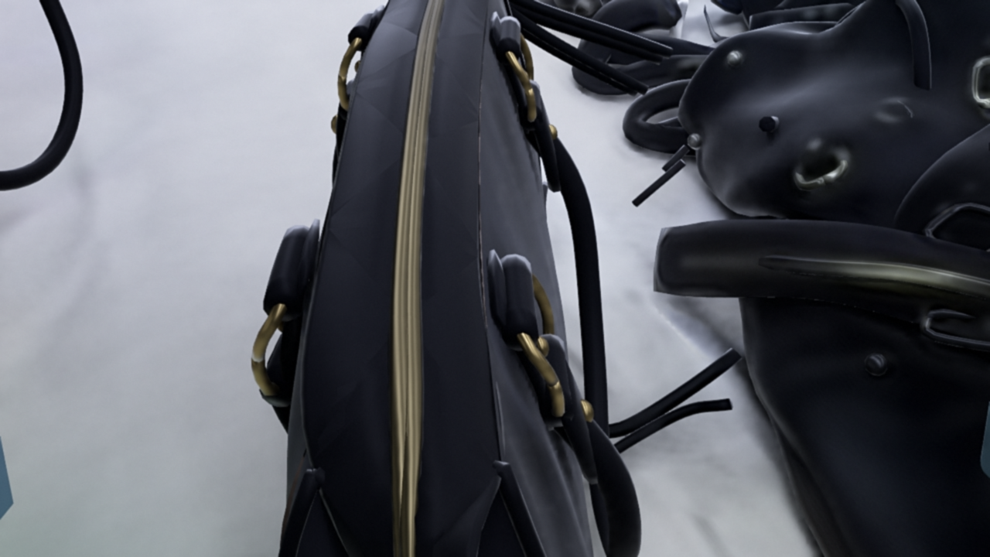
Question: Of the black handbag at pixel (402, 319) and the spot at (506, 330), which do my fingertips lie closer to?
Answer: black handbag at pixel (402, 319)

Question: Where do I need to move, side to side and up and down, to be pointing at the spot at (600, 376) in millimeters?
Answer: right: 54, then down: 138

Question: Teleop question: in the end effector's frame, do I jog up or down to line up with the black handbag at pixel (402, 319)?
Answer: down

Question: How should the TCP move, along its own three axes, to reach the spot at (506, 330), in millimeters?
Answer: right: 7, then down: 50, then forward: 136

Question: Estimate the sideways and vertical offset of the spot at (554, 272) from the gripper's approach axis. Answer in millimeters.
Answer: right: 33, then down: 87

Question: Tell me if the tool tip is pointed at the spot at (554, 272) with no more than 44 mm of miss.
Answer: No.

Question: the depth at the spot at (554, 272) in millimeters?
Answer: 387

